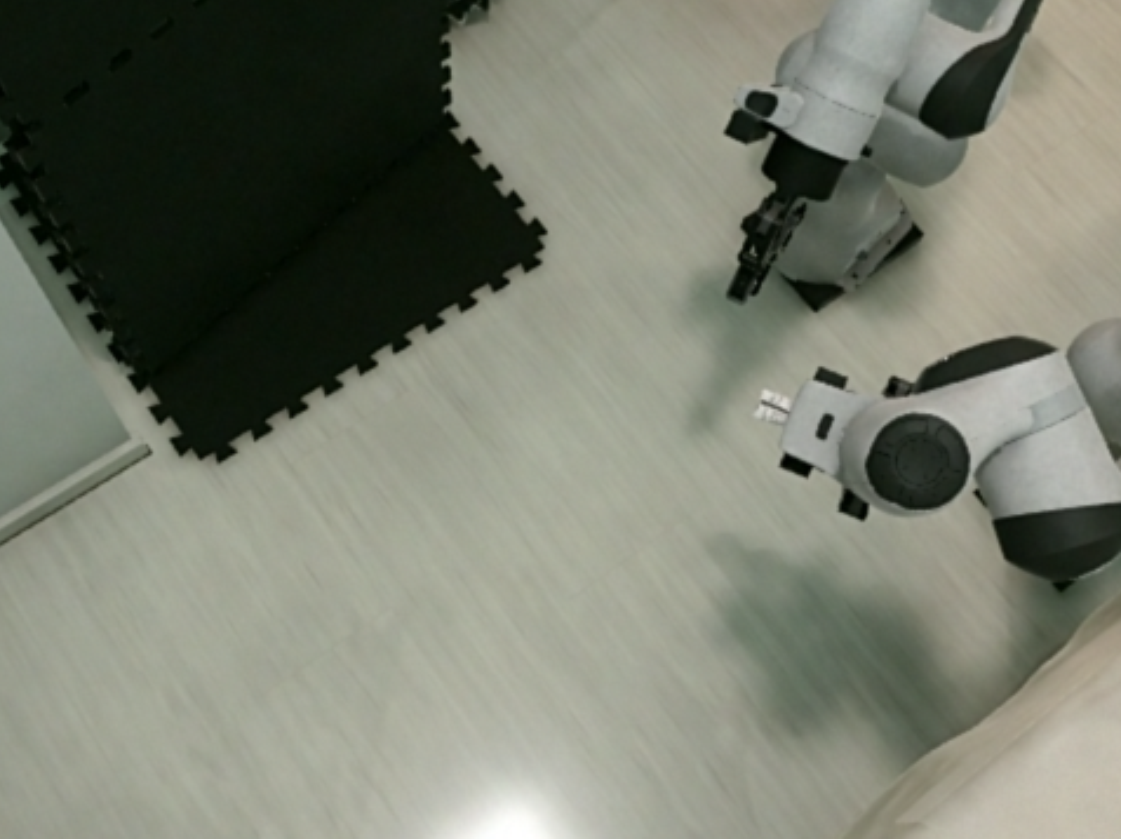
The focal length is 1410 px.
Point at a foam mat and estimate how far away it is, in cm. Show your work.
Position in the image: (363, 304)
Edge pixels: (176, 448), (502, 180)
Size in the image = √((502 − 176)² + (448 − 180)²) = 422 px
Physical size ≈ 59.7 cm
Distance = focal length × physical size ÷ size in the image = 1410 × 59.7 ÷ 422 = 199.5 cm
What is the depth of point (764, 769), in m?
1.748
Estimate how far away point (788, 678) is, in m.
1.796
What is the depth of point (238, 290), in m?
1.927
